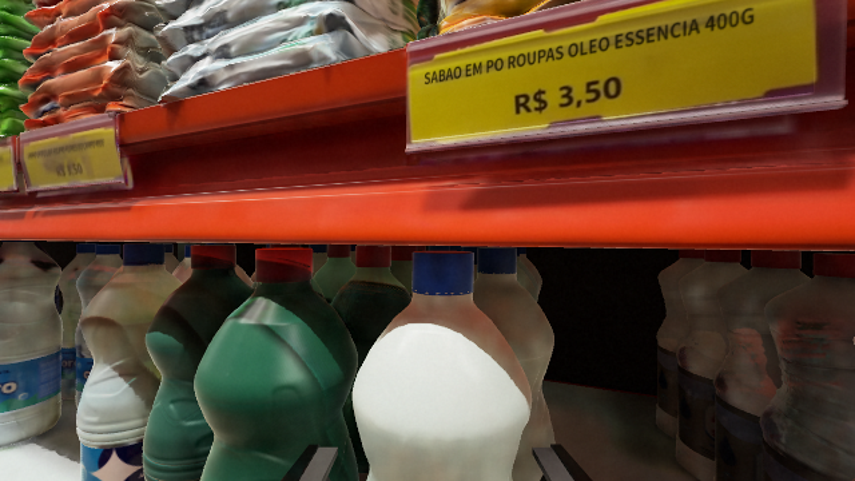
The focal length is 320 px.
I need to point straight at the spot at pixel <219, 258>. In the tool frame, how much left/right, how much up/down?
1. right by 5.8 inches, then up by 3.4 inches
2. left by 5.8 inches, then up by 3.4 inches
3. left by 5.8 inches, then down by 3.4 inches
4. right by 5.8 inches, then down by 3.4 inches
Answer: 2
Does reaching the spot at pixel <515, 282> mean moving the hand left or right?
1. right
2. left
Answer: 1
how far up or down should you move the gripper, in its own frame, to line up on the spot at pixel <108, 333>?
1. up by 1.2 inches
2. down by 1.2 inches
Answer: 1
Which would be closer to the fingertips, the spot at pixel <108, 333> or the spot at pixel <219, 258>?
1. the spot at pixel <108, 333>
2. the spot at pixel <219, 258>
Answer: 2
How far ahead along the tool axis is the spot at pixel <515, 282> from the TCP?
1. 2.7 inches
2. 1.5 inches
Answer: 1
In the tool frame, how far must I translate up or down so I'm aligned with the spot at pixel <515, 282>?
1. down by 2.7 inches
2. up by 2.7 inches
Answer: 2
